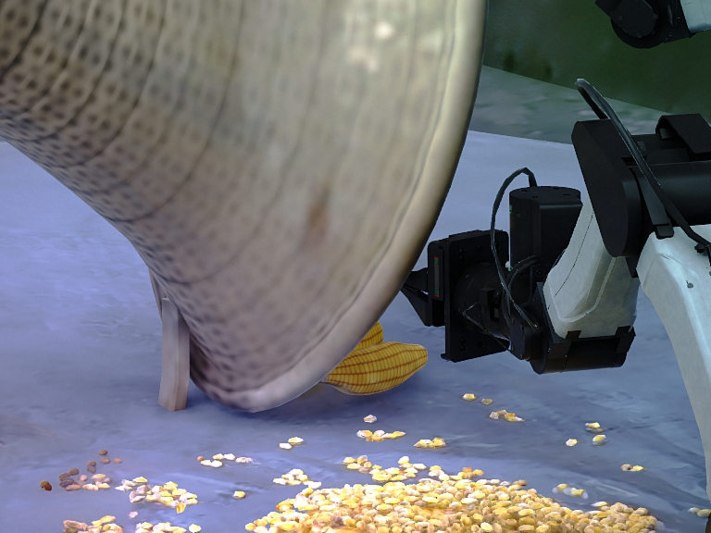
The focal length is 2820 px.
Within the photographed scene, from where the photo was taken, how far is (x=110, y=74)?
7.265 feet

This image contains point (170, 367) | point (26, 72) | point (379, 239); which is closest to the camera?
point (26, 72)

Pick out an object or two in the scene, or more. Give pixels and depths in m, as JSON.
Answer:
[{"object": "corn ear", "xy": [355, 377], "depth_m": 2.497}]

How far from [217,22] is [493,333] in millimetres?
335

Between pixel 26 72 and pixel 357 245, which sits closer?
pixel 26 72

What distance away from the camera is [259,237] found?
7.675ft

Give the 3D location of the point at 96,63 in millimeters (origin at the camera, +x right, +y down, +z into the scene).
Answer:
(-202, -159, 2203)

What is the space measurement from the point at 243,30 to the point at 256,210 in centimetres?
15.3

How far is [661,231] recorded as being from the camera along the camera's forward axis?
1904 millimetres

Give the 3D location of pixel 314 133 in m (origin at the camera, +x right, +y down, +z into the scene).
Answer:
(-0.034, -0.109, 2.310)

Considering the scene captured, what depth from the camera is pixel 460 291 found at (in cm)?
229.4

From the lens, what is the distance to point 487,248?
2314 millimetres

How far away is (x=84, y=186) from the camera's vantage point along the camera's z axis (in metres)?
2.350

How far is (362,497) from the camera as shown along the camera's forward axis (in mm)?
2145

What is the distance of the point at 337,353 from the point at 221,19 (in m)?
0.309

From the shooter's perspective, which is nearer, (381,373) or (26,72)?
(26,72)

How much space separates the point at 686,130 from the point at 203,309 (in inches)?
22.95

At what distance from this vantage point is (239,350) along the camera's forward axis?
2.433m
